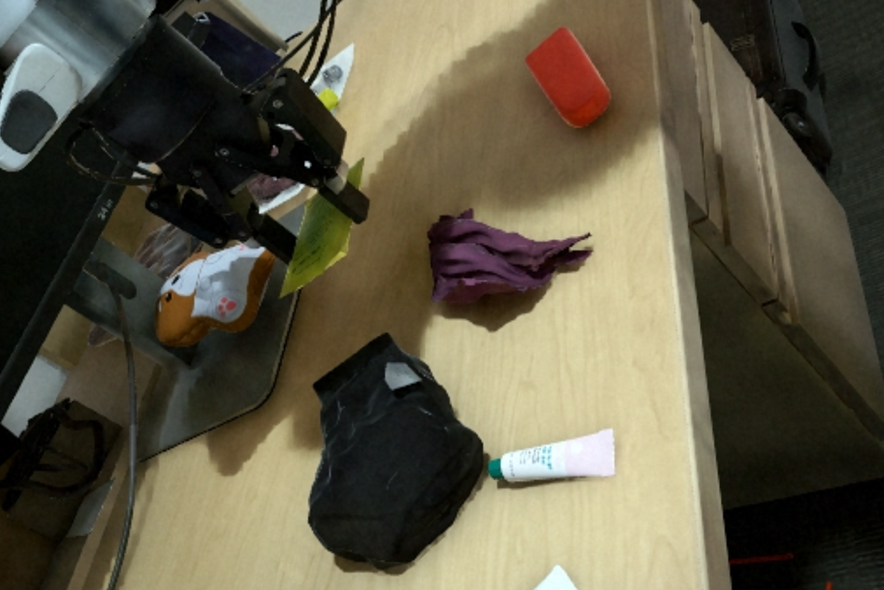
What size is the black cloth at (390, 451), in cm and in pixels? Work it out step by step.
Actual size ≈ 10.4 cm
Edge pixels: (308, 512), (451, 407)
Apparent size = √((451 − 308)² + (512 − 407)²) = 177 px
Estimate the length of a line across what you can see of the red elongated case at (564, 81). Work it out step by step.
Actual size ≈ 4.0 cm
Edge pixels: (546, 94), (593, 63)
Apparent size = √((593 − 546)² + (94 − 63)²) = 56 px
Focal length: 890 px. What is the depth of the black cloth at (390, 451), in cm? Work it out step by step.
Distance = focal length × actual size / apparent size = 890 × 10.4 / 177 = 52.3 cm
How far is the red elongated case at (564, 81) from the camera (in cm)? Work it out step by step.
Distance = focal length × actual size / apparent size = 890 × 4.0 / 56 = 63.6 cm
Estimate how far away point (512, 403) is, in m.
0.517
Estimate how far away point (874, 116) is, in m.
1.472
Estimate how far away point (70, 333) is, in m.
1.101
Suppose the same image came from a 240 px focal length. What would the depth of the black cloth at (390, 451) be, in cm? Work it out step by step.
Distance = focal length × actual size / apparent size = 240 × 10.4 / 177 = 14.1 cm
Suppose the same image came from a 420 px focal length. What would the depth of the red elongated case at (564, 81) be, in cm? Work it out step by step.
Distance = focal length × actual size / apparent size = 420 × 4.0 / 56 = 30.0 cm
